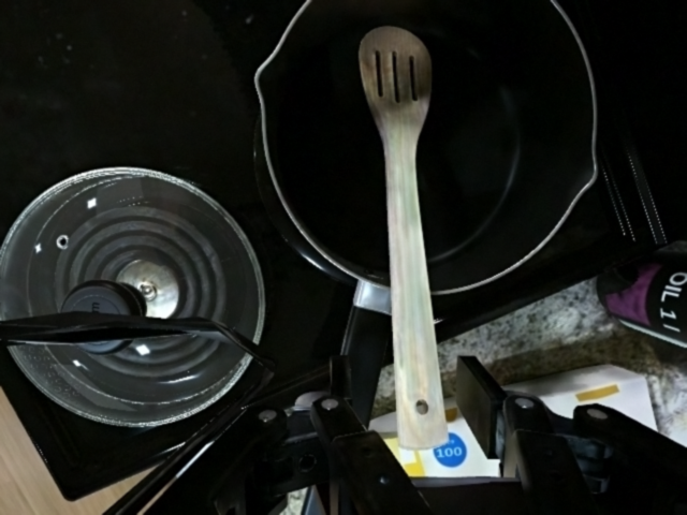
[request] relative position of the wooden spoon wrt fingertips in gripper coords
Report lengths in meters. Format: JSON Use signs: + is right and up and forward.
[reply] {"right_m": 0.02, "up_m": 0.04, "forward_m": 0.09}
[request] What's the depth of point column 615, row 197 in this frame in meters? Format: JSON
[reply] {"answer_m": 0.36}
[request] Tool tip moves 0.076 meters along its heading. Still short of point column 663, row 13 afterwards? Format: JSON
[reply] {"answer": true}
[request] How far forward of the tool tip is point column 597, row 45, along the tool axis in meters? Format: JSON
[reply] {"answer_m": 0.19}
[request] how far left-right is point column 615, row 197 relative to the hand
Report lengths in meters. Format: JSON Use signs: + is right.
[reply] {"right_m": 0.23}
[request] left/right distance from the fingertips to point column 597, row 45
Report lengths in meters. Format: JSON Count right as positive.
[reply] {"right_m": 0.19}
